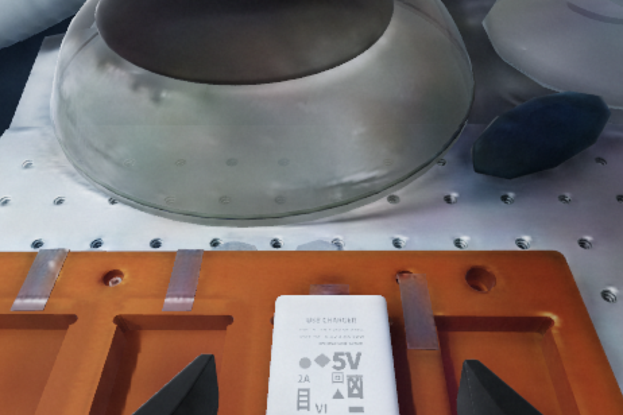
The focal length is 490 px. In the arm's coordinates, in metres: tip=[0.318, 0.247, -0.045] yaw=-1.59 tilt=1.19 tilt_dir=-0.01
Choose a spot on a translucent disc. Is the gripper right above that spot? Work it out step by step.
Translucent disc: pixel (537, 31)
Where the gripper would land: (335, 412)
Error right in the image ≈ 0.114 m
Error up in the image ≈ 0.218 m
Image right, in the arm's axes = (cos(yaw), sin(yaw)) = (cos(-1.59), sin(-1.59)) = (-0.019, -1.000)
Image up, in the arm's axes = (-sin(yaw), cos(yaw)) = (1.000, -0.019)
Move = error right × image right + error up × image up = 0.114 × (-0.019, -1.000) + 0.218 × (1.000, -0.019) = (0.216, -0.118) m
Target = tip + move = (0.318, 0.247) + (0.216, -0.118) = (0.534, 0.129) m
Length of the move = √(0.216² + (-0.118)²) = 0.246 m
Lined up (within 0.02 m)? 0.246 ≥ 0.02, so no
